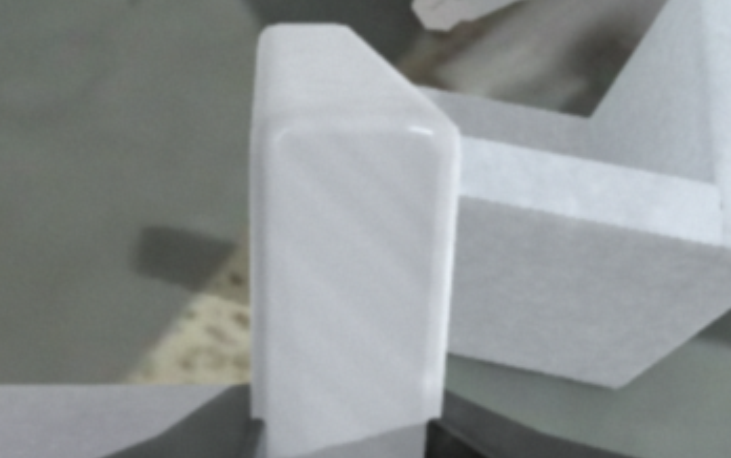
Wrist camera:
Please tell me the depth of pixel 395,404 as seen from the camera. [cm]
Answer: 7.6
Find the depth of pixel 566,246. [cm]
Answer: 25.4
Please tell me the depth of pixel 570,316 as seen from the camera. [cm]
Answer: 29.4
